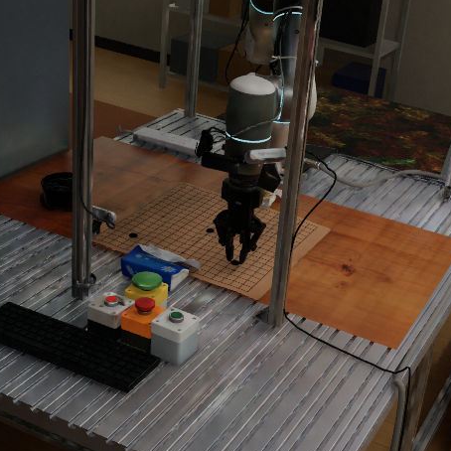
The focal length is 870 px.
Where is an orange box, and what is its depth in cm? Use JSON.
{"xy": [137, 331], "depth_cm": 172.7}
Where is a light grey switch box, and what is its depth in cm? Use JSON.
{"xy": [172, 329], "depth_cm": 168.4}
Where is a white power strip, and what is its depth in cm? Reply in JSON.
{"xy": [185, 143], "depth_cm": 268.3}
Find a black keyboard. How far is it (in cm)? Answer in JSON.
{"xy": [79, 349], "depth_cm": 168.1}
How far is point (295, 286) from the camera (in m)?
2.041
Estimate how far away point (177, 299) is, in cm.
192.7
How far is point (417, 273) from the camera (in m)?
2.175
